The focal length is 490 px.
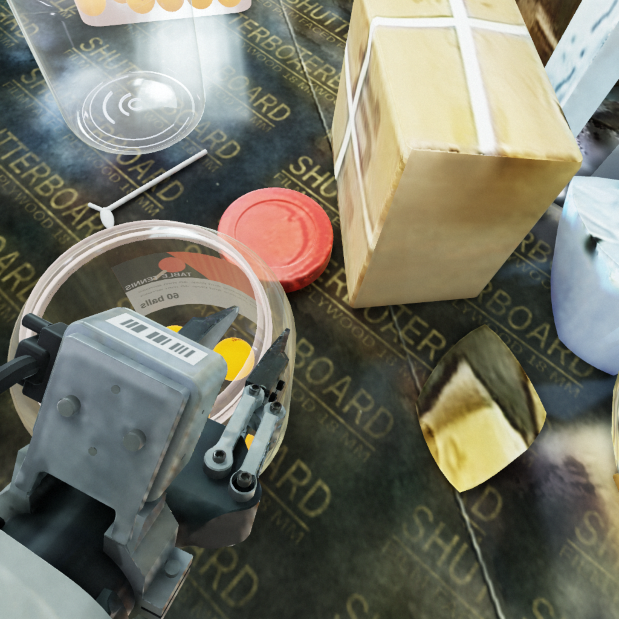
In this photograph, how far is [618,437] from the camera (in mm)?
445

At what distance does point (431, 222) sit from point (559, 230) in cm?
19.8

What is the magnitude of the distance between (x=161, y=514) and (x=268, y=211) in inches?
17.19

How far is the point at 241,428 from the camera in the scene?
198mm

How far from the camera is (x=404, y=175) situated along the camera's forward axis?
0.368m

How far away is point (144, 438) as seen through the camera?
129 mm

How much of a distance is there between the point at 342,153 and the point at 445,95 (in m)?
0.199

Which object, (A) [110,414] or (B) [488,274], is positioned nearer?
(A) [110,414]

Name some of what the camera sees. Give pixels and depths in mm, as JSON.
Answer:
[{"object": "white stick", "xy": [107, 218], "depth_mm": 553}, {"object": "strapped brown parcel", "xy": [440, 199], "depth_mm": 393}]

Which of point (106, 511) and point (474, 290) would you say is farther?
point (474, 290)

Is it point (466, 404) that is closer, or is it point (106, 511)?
point (106, 511)

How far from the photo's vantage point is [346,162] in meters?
0.543

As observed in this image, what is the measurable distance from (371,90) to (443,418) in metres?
0.307

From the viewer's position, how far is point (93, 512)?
15.0 centimetres

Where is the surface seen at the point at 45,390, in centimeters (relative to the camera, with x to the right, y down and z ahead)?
(-7.4, 2.3, 13.8)

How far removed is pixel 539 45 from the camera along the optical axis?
580 millimetres

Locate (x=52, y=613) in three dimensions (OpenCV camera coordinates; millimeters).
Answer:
(-64, 75, 122)

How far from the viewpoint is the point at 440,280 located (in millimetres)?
501
